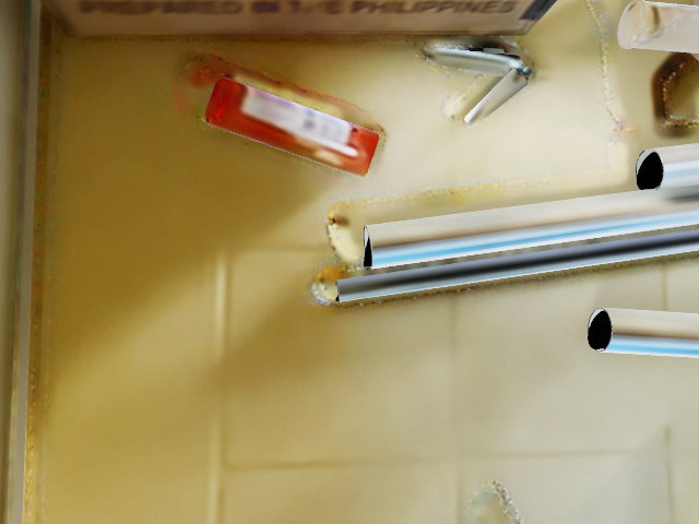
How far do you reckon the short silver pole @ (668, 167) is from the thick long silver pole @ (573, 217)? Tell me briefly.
That's roughly 5.2 cm.
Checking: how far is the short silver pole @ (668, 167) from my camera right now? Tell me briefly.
It's about 26.2 cm away.
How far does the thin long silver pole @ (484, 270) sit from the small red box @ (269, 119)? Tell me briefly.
They're about 12.1 cm apart.
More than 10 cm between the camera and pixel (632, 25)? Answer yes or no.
yes
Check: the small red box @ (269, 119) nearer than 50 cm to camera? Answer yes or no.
yes
